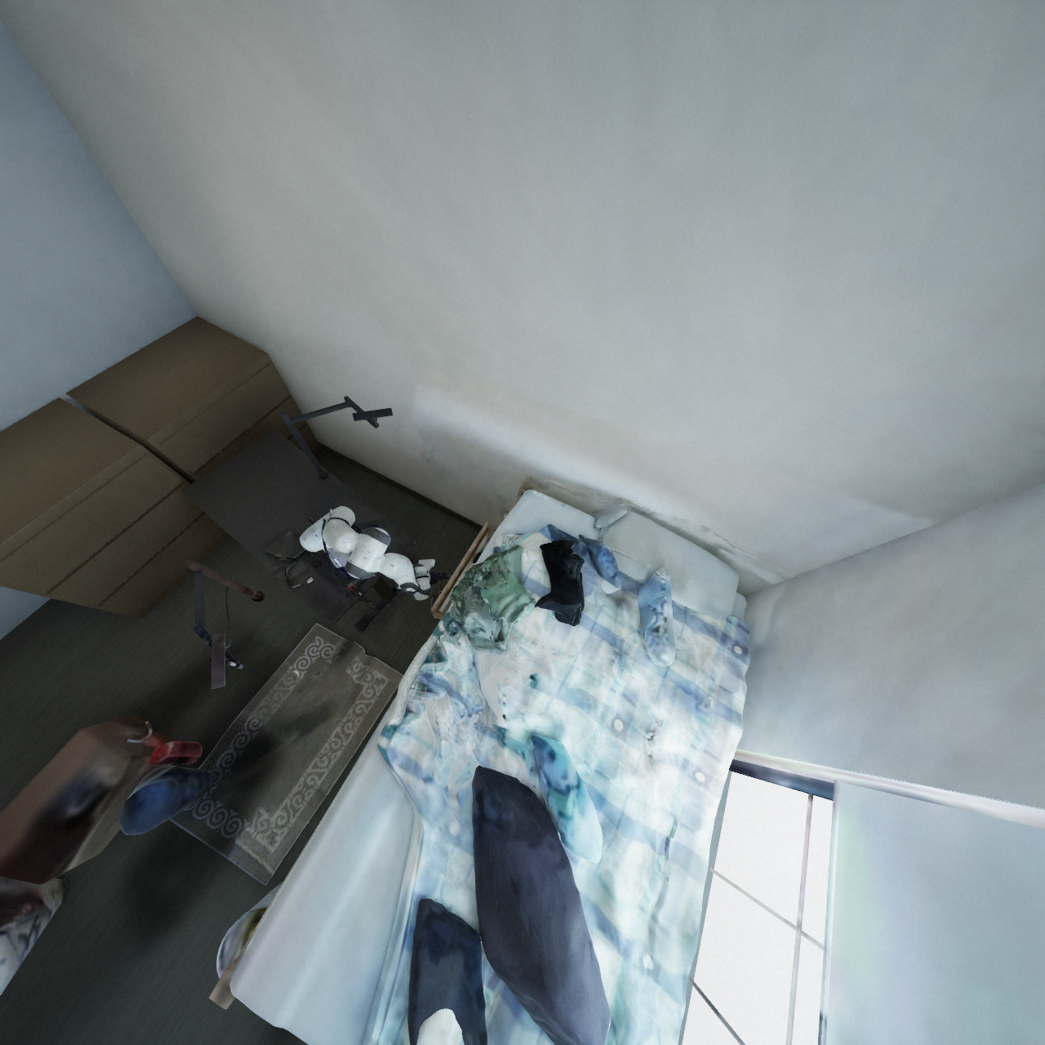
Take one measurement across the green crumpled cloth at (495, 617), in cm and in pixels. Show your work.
Physical span ≈ 38.2 cm
Opposite edges: (482, 562), (504, 651)
Apparent span = √((504 - 482)² + (651 - 562)²) = 92 px
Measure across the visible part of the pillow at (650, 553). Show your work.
Physical span ≈ 76.0 cm
Opposite edges: (594, 523), (734, 599)
Apparent span = √((734 - 594)² + (599 - 523)²) = 159 px
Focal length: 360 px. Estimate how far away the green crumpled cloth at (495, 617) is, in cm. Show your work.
Distance = focal length × physical span / apparent span = 360 × 38.2 / 92 = 149.5 cm
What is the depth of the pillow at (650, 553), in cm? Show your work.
Distance = focal length × physical span / apparent span = 360 × 76.0 / 159 = 172.1 cm
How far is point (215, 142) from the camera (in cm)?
128.0
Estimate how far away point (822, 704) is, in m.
1.282
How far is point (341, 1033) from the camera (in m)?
1.032
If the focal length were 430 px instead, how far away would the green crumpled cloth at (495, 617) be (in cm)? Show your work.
Distance = focal length × physical span / apparent span = 430 × 38.2 / 92 = 178.5 cm
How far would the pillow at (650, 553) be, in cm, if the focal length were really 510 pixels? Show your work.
Distance = focal length × physical span / apparent span = 510 × 76.0 / 159 = 243.8 cm
